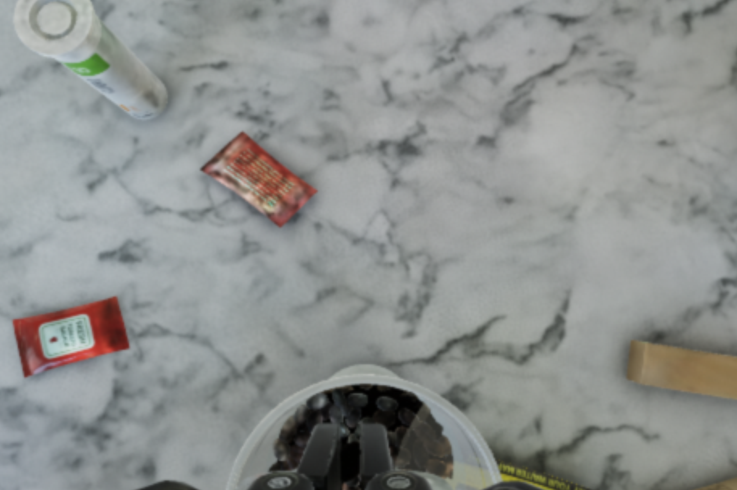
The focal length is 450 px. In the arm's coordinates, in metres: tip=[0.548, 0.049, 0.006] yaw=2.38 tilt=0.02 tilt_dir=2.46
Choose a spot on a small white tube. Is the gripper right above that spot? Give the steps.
Small white tube: pixel (145, 92)
Spot straight below the gripper: (353, 399)
Error right in the image: about -0.122 m
Error up in the image: about 0.159 m
Image right, in the arm's axes = (cos(yaw), sin(yaw)) = (cos(2.38), sin(2.38)) = (-0.724, 0.690)
Image up, in the arm's axes = (-sin(yaw), cos(yaw)) = (-0.690, -0.724)
Move = error right * image right + error up * image up = -0.122 * (-0.724, 0.690) + 0.159 * (-0.690, -0.724) = (-0.021, -0.199) m
Goal = tip + move = (0.548, 0.049) + (-0.021, -0.199) = (0.527, -0.150) m
Distance to move = sqrt((-0.021)^2 + (-0.199)^2) = 0.200 m
Lined up (within 0.02 m)? 0.200 >= 0.02, so no
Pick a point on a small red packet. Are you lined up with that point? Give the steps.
Small red packet: pixel (244, 168)
Spot straight below the gripper: (353, 399)
Error right in the image: about -0.069 m
Error up in the image: about 0.119 m
Image right, in the arm's axes = (cos(yaw), sin(yaw)) = (cos(2.38), sin(2.38)) = (-0.724, 0.690)
Image up, in the arm's axes = (-sin(yaw), cos(yaw)) = (-0.690, -0.724)
Move = error right * image right + error up * image up = -0.069 * (-0.724, 0.690) + 0.119 * (-0.690, -0.724) = (-0.032, -0.134) m
Goal = tip + move = (0.548, 0.049) + (-0.032, -0.134) = (0.516, -0.085) m
Distance to move = sqrt((-0.032)^2 + (-0.134)^2) = 0.138 m
Lined up (within 0.02 m)? 0.138 >= 0.02, so no
